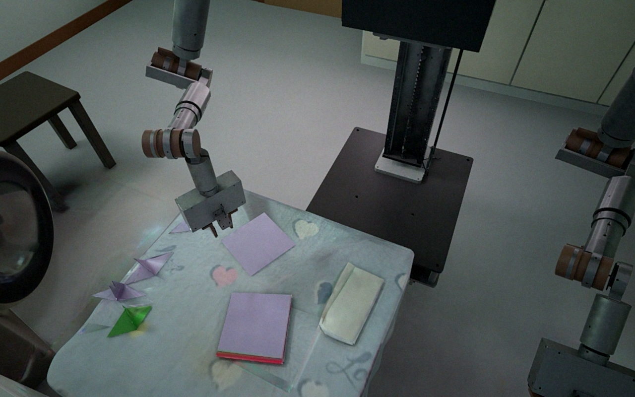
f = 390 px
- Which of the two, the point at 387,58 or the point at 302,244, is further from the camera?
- The point at 387,58
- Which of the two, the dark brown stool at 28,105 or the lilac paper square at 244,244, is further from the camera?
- The dark brown stool
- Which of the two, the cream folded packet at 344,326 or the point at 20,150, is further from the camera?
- The point at 20,150
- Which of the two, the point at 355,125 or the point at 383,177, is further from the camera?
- The point at 355,125
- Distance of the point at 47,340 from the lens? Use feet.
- ~4.7 feet
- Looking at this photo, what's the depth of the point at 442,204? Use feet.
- ~4.3 feet
